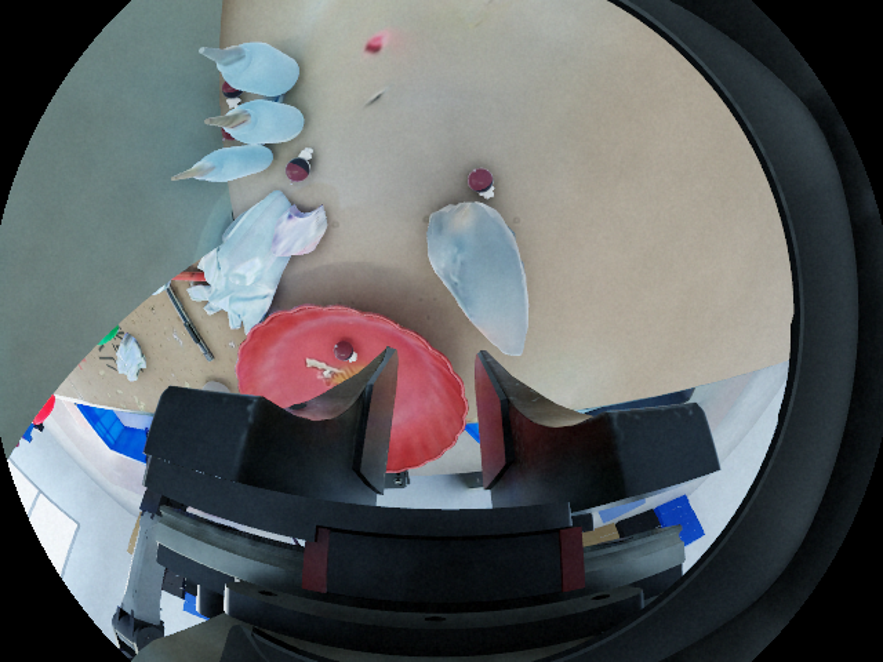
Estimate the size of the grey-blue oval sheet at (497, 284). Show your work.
Real size ≈ 12.0 cm
Edges: (443, 208), (528, 327)
Size in the image = √((528 − 443)² + (327 − 208)²) = 146 px
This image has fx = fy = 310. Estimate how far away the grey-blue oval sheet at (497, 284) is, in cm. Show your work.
Depth = focal length × real size / size in the image = 310 × 12.0 / 146 = 25.5 cm
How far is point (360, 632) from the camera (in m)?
0.020
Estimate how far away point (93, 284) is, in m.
0.093
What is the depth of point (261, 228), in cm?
21.8
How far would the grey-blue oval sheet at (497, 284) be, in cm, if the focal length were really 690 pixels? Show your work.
Depth = focal length × real size / size in the image = 690 × 12.0 / 146 = 56.7 cm
